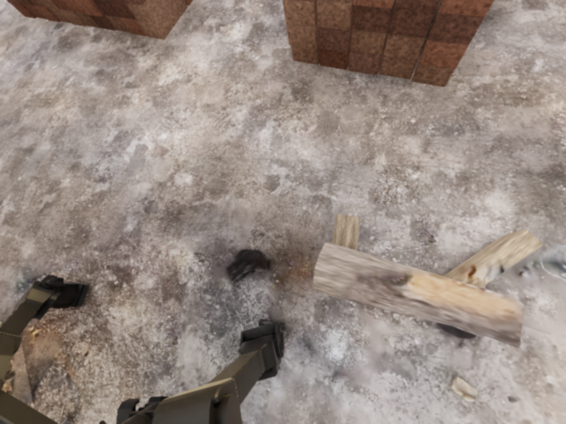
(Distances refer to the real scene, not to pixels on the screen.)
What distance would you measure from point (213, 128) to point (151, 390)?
0.803 metres

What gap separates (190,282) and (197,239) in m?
0.125

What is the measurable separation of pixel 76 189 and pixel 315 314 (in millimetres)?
950

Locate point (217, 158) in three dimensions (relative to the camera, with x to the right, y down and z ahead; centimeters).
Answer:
(-22.5, -18.2, 82.0)

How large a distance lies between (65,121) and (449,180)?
145.6cm

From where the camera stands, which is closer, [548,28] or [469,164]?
[469,164]

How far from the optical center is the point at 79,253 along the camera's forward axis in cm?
79.2

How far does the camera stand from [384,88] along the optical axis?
0.794 m

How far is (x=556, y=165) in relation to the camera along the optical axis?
623 mm

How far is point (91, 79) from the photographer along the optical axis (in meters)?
1.086

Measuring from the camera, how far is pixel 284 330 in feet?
1.997

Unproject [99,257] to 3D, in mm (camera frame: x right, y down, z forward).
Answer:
(-588, 146, 774)

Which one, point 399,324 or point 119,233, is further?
point 119,233

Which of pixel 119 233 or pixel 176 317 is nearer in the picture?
pixel 176 317

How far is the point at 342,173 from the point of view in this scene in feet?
2.367

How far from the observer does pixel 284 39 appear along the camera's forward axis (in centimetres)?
95.2

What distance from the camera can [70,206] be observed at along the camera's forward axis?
0.865 meters
